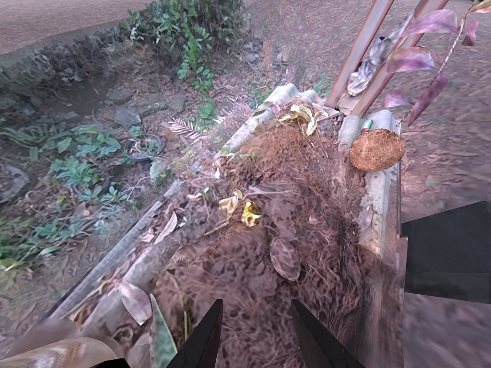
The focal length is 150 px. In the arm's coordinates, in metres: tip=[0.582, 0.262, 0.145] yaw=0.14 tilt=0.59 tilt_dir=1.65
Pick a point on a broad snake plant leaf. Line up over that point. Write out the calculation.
Broad snake plant leaf: at (165, 350)
Spot straight below the gripper: (249, 291)
Gap right in the image ≈ -0.090 m
Gap up in the image ≈ -0.055 m
Image right, in the arm's axes = (cos(yaw), sin(yaw)) = (cos(0.14), sin(0.14)) = (0.990, 0.140)
Image up, in the arm's axes = (-sin(yaw), cos(yaw)) = (-0.140, 0.990)
Move = gap right * image right + gap up * image up = -0.090 * (0.990, 0.140) + (-0.055) * (-0.140, 0.990) = (-0.081, -0.067) m
Target = tip + move = (0.582, 0.262) + (-0.081, -0.067) = (0.501, 0.195) m
Length of the move = sqrt((-0.081)^2 + (-0.067)^2) = 0.105 m
Lined up before the move (within 0.02 m)? 0.105 >= 0.02, so no
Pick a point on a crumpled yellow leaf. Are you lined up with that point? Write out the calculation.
Crumpled yellow leaf: at (250, 211)
Spot straight below the gripper: (249, 291)
Gap right in the image ≈ 0.005 m
Gap up in the image ≈ 0.099 m
Image right, in the arm's axes = (cos(yaw), sin(yaw)) = (cos(0.14), sin(0.14)) = (0.990, 0.140)
Image up, in the arm's axes = (-sin(yaw), cos(yaw)) = (-0.140, 0.990)
Move = gap right * image right + gap up * image up = 0.005 * (0.990, 0.140) + 0.099 * (-0.140, 0.990) = (-0.009, 0.099) m
Target = tip + move = (0.582, 0.262) + (-0.009, 0.099) = (0.573, 0.361) m
Length of the move = sqrt((-0.009)^2 + 0.099^2) = 0.099 m
Lined up (within 0.02 m)? 0.099 >= 0.02, so no
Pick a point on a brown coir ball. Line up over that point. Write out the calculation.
Brown coir ball: at (372, 150)
Spot straight below the gripper: (249, 291)
Gap right in the image ≈ 0.231 m
Gap up in the image ≈ 0.210 m
Image right, in the arm's axes = (cos(yaw), sin(yaw)) = (cos(0.14), sin(0.14)) = (0.990, 0.140)
Image up, in the arm's axes = (-sin(yaw), cos(yaw)) = (-0.140, 0.990)
Move = gap right * image right + gap up * image up = 0.231 * (0.990, 0.140) + 0.210 * (-0.140, 0.990) = (0.199, 0.240) m
Target = tip + move = (0.582, 0.262) + (0.199, 0.240) = (0.781, 0.502) m
Length of the move = sqrt(0.199^2 + 0.240^2) = 0.312 m
Lined up before the move (within 0.02 m)? 0.312 >= 0.02, so no
